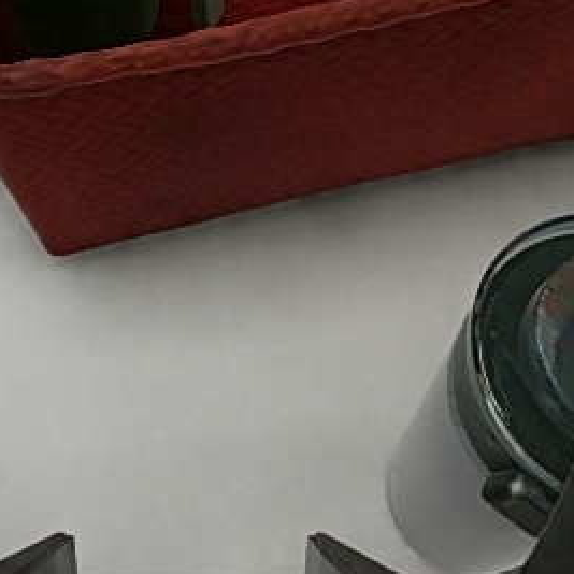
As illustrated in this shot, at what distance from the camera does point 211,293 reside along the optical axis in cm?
48.8

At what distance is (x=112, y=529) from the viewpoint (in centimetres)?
44.8

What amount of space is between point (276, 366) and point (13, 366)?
0.12 metres

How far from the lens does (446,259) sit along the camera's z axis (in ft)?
1.65

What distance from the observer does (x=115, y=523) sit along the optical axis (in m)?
0.45

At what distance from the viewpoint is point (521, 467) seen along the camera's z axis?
27.6cm

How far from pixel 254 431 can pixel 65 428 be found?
0.275ft

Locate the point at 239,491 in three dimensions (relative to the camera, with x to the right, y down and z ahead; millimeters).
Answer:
(-21, 86, 457)

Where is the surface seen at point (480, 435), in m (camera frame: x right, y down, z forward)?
(0.051, 0.039, 0.287)

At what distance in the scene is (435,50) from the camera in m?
0.40

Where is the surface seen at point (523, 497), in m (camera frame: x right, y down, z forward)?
(0.058, 0.051, 0.272)

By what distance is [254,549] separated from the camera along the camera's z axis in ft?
1.48

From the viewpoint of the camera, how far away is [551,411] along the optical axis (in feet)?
0.89

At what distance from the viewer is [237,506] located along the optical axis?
45.5 cm
